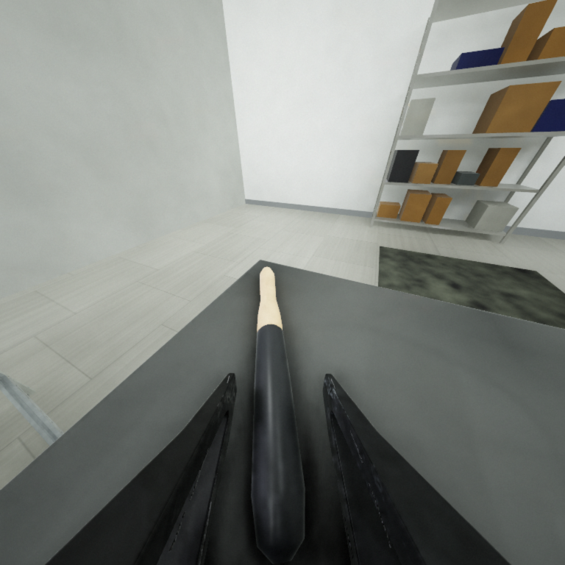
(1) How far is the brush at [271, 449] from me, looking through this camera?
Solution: 0.071 metres
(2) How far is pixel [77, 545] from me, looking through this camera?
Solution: 0.032 metres
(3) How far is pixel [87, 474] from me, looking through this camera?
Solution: 0.080 metres
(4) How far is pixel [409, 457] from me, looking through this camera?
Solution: 0.085 metres
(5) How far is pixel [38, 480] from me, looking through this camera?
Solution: 0.079 metres
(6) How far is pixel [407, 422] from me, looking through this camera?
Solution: 0.095 metres
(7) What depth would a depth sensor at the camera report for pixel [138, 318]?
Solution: 1.164 metres
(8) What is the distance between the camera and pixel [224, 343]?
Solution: 0.134 metres
